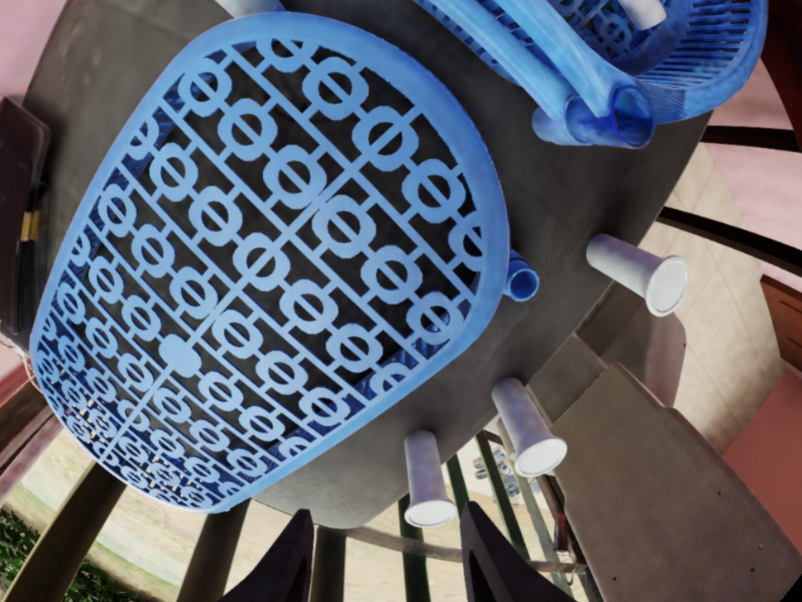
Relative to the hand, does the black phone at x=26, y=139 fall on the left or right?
left

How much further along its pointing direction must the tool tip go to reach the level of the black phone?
around 9.0 cm

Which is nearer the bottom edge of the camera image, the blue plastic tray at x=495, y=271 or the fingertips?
the fingertips

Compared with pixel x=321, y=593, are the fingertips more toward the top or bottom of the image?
top

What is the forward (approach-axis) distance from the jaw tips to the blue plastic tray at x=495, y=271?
around 6.2 cm

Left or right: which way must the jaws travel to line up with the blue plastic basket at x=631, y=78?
right

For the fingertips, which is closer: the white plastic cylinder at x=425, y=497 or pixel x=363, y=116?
the white plastic cylinder at x=425, y=497

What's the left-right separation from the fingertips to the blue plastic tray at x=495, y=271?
4.2 cm right

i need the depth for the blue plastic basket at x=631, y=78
around 8.4 cm

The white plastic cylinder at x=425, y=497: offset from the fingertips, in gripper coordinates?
2.3 cm right, then 7.3 cm down, then 6.1 cm forward

